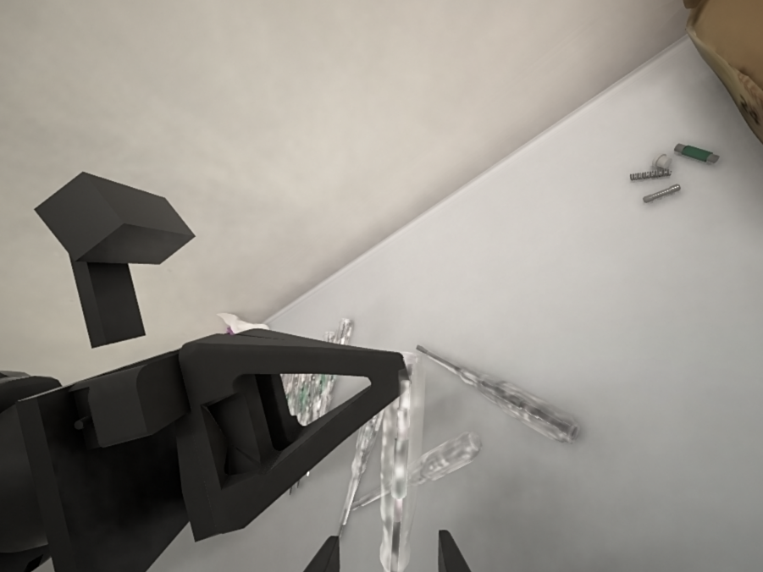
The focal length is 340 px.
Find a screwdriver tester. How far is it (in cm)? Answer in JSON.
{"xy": [394, 519], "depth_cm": 13.4}
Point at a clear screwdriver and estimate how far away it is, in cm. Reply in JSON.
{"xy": [434, 459], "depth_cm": 24.2}
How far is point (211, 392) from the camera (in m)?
0.12
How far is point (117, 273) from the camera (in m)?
0.14
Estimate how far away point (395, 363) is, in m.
0.14
